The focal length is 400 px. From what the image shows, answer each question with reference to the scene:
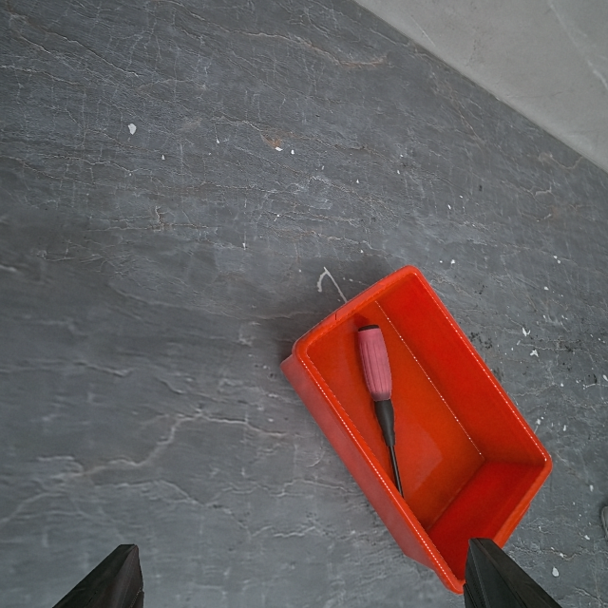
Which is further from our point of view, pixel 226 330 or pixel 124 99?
pixel 124 99

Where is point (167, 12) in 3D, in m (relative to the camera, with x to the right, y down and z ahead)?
(-0.132, -0.283, 0.392)

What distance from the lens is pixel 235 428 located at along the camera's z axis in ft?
0.98

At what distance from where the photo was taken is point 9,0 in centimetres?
33.4

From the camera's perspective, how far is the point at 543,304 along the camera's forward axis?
47.0cm

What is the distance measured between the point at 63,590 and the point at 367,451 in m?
0.20

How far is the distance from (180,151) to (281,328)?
0.18 meters

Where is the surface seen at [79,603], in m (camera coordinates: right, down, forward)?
(-0.039, 0.052, 0.070)

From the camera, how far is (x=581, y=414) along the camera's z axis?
0.44 metres

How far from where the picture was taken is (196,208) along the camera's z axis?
1.116 feet

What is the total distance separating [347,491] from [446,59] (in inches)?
22.85

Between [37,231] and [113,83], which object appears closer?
[37,231]

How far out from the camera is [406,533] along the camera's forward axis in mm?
289

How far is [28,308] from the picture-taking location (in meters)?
0.27

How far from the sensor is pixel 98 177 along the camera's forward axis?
31.7 centimetres

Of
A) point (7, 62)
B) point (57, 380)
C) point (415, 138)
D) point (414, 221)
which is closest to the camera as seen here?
point (57, 380)

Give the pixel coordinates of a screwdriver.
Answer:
[383,390]

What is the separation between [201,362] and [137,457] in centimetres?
7.6
